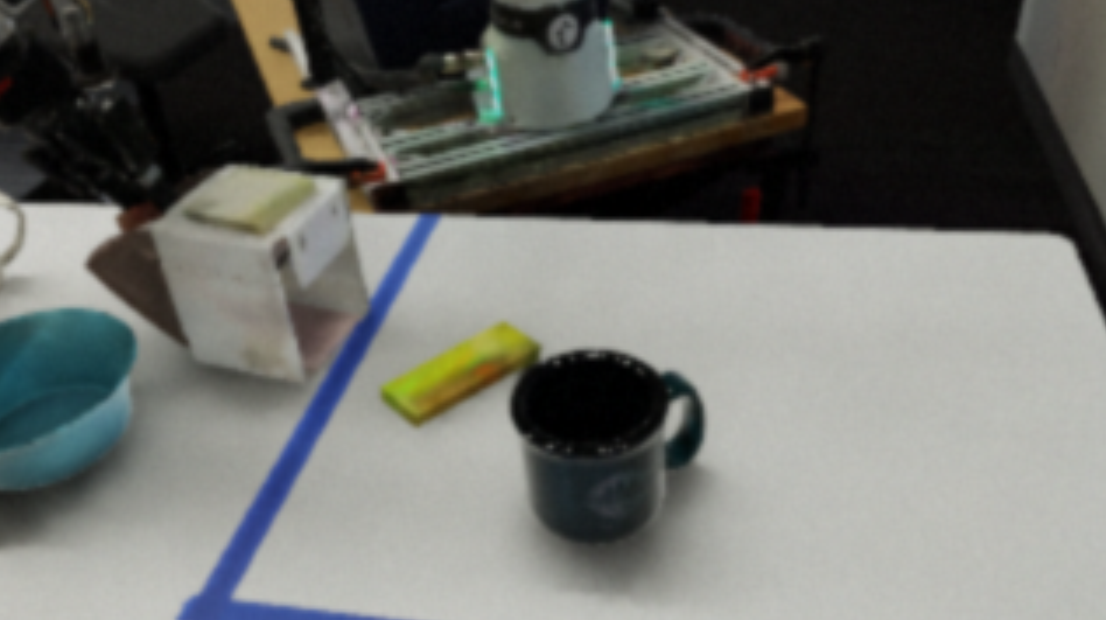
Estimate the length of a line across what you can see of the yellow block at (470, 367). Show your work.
Real span ≈ 13.2 cm
Endpoints: (393, 409), (529, 336)
Apparent span = √((529 − 393)² + (409 − 336)²) = 154 px
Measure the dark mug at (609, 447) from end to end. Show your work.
Real span ≈ 12.8 cm
Endpoints: (609, 351), (609, 542)
Apparent span = 542 − 351 = 191 px
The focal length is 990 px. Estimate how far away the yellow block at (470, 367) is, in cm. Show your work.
Depth = focal length × real span / apparent span = 990 × 13.2 / 154 = 84.9 cm
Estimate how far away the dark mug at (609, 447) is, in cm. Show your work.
Depth = focal length × real span / apparent span = 990 × 12.8 / 191 = 66.3 cm
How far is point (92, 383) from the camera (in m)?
0.851
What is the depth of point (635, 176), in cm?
123.1
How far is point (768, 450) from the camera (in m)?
0.725
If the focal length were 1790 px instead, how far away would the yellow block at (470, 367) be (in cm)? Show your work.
Depth = focal length × real span / apparent span = 1790 × 13.2 / 154 = 153.4 cm
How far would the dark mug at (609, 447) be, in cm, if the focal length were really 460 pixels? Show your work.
Depth = focal length × real span / apparent span = 460 × 12.8 / 191 = 30.8 cm
